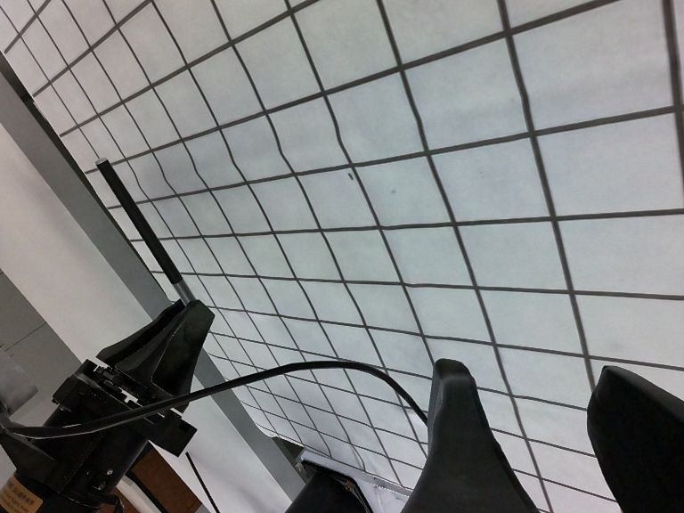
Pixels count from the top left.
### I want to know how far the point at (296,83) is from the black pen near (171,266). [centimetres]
~16.9 centimetres.

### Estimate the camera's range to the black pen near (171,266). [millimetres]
~343 millimetres.

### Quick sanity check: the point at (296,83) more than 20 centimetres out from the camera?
Yes.

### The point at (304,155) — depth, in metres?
~0.267 metres.

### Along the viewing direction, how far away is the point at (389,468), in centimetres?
~43.9 centimetres.

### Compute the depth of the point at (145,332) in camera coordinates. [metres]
~0.345 metres.

